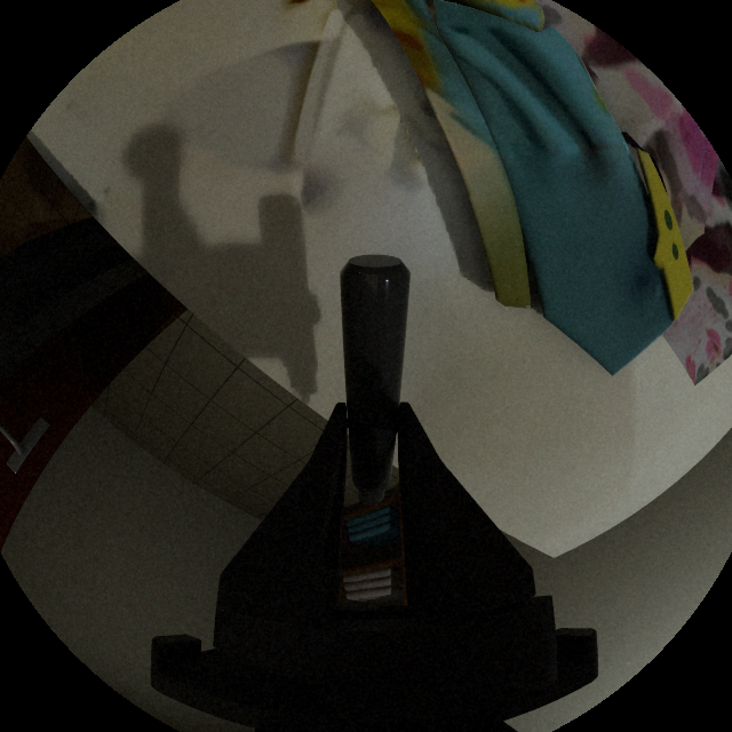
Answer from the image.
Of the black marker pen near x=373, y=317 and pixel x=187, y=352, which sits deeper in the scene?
pixel x=187, y=352

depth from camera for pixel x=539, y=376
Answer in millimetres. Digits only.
184

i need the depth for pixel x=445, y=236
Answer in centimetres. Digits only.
13.3

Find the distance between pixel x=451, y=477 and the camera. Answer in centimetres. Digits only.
6.9

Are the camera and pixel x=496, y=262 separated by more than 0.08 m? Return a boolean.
True

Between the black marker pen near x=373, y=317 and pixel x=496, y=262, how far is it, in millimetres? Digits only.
83

